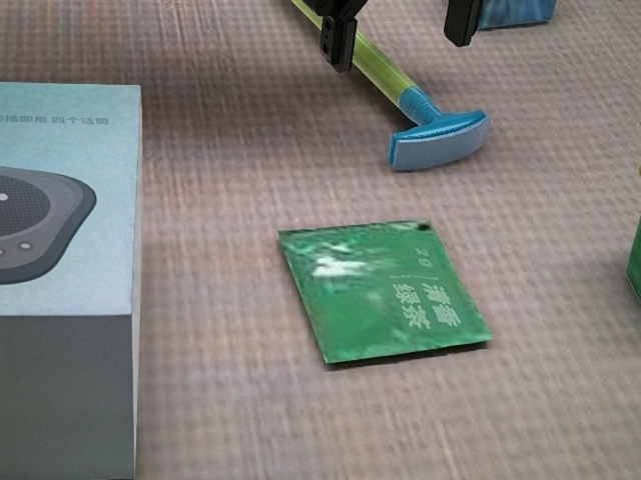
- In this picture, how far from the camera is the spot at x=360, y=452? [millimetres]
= 483
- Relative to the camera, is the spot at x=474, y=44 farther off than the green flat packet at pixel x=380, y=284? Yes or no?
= Yes.
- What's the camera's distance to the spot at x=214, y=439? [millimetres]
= 480
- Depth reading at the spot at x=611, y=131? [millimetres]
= 715
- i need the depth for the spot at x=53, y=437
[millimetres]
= 433
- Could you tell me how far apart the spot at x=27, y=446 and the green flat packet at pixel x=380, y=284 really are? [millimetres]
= 206
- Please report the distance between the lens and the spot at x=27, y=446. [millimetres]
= 435
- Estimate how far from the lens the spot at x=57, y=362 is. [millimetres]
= 405
